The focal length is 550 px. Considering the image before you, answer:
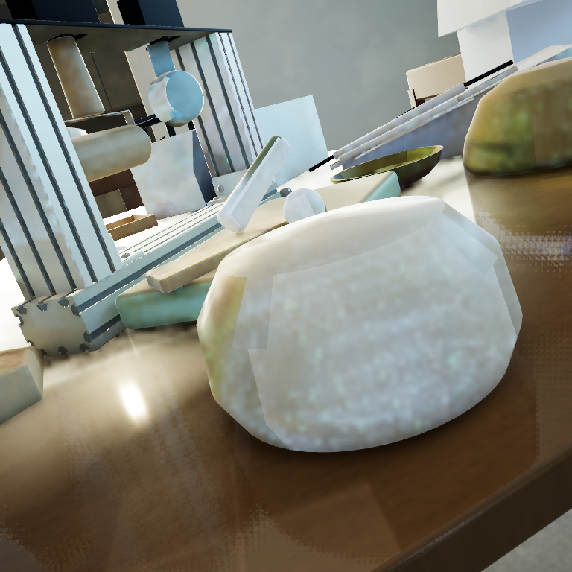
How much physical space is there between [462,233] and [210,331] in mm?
119

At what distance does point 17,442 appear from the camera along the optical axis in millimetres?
335

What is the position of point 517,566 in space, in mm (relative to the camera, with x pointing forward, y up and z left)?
(1032, -525, -433)

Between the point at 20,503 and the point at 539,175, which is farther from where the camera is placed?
the point at 539,175

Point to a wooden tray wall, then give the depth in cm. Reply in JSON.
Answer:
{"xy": [132, 229], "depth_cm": 117.3}

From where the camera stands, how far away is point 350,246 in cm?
22.8

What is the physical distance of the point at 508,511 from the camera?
18.3 cm

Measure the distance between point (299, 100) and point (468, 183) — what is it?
2.670ft

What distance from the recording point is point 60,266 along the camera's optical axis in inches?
18.31

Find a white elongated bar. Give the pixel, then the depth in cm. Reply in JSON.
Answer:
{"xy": [249, 199], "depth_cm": 51.0}

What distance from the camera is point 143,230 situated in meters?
1.18

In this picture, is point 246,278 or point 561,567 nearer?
point 246,278

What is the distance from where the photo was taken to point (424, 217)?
0.24m

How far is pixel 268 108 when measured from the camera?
1.21 metres

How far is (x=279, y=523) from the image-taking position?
200 millimetres

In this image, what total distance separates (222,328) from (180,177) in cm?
104.5

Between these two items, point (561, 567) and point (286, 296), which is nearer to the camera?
point (286, 296)

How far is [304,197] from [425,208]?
0.774ft

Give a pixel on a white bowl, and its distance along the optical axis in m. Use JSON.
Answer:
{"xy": [346, 375], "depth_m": 0.210}

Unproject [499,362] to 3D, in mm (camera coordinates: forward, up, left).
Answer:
(229, -32, -89)
